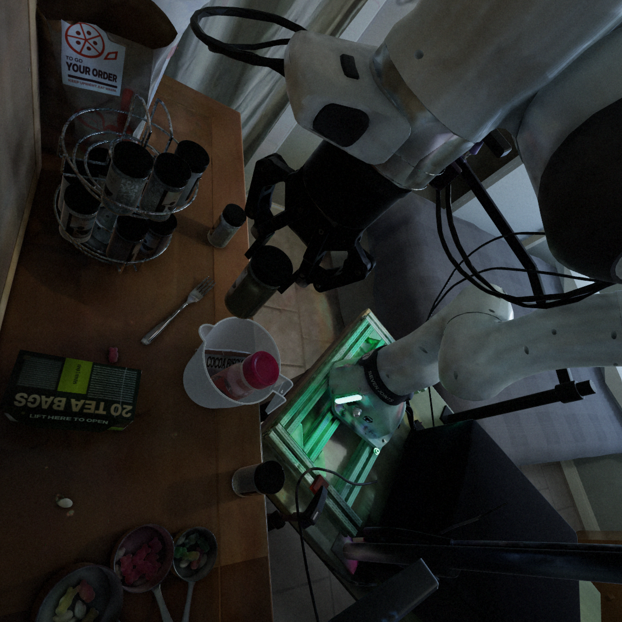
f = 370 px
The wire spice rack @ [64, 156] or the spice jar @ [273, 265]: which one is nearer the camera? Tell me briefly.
the spice jar
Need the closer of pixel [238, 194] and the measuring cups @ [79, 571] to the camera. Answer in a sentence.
The measuring cups @ [79, 571] are closer.
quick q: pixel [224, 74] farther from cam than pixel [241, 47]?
yes
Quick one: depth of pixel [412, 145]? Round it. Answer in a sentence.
I'd say 23 cm.
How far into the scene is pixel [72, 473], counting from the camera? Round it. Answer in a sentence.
Pixel [72, 473] sits about 46 cm away.
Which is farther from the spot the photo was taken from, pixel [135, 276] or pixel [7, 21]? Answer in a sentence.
Pixel [135, 276] is farther.
